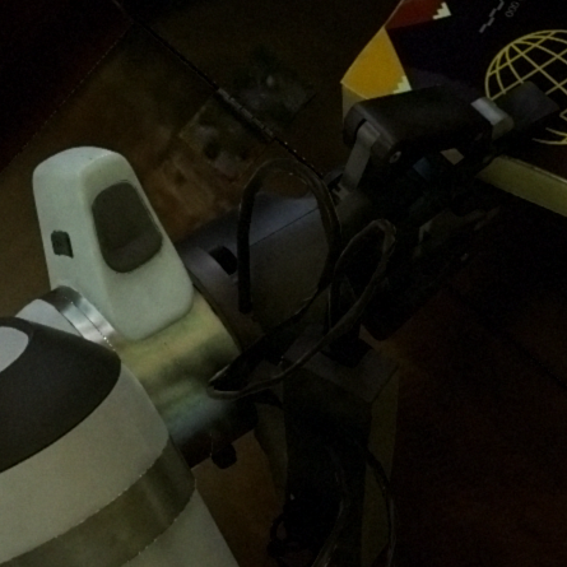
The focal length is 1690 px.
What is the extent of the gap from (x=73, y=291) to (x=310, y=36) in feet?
0.952

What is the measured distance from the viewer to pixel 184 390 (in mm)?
625

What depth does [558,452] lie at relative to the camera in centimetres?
81.4

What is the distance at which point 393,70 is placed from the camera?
73.7cm

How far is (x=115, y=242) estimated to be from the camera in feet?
2.042

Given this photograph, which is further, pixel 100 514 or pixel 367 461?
pixel 367 461

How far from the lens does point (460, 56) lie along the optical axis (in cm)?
73.9

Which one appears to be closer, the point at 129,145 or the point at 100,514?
the point at 100,514

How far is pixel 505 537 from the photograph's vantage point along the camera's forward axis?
2.669 ft

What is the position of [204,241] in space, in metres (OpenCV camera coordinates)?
(-0.031, -0.016, 0.657)

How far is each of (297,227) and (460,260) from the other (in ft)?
0.372

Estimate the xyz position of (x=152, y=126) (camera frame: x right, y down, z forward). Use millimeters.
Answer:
(-69, -82, 892)

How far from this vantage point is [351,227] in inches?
26.27

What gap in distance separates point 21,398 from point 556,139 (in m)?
0.288

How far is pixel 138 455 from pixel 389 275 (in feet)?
0.653

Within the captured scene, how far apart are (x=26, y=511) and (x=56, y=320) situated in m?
0.129

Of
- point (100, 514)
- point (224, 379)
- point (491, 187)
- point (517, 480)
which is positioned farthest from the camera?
point (517, 480)

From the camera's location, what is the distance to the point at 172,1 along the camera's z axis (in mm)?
902

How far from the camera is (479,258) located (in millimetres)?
840

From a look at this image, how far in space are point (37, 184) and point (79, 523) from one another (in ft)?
0.615

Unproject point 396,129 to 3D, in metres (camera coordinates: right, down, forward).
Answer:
(0.043, -0.059, 0.648)

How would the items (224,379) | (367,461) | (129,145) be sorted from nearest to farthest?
(367,461), (224,379), (129,145)

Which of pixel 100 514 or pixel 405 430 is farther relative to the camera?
pixel 405 430
